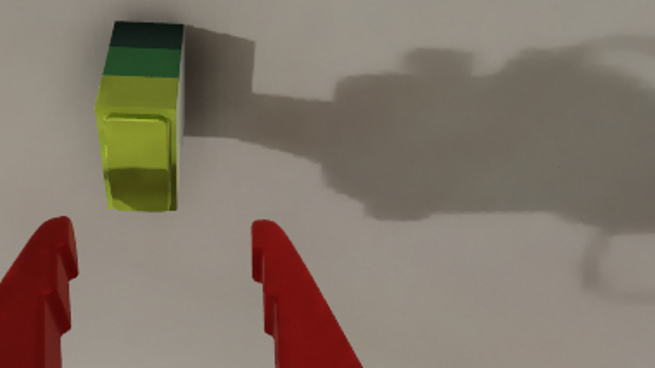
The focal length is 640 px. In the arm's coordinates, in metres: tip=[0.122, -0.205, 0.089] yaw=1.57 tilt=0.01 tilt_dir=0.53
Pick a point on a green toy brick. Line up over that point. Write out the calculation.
Green toy brick: pixel (137, 101)
Spot straight below the gripper: (173, 166)
Offset right in the image ≈ -0.006 m
Offset up in the image ≈ 0.017 m
Image right, in the arm's axes = (cos(yaw), sin(yaw)) = (cos(1.57), sin(1.57)) = (0.001, 1.000)
Image up, in the arm's axes = (-sin(yaw), cos(yaw)) = (-1.000, 0.001)
Move = offset right × image right + offset up × image up = -0.006 × (0.001, 1.000) + 0.017 × (-1.000, 0.001) = (-0.017, -0.006) m
Target = tip + move = (0.122, -0.205) + (-0.017, -0.006) = (0.105, -0.211) m
Distance to move = √((-0.017)² + (-0.006)²) = 0.018 m
Already lined up (within 0.02 m)? 0.018 < 0.02, so yes
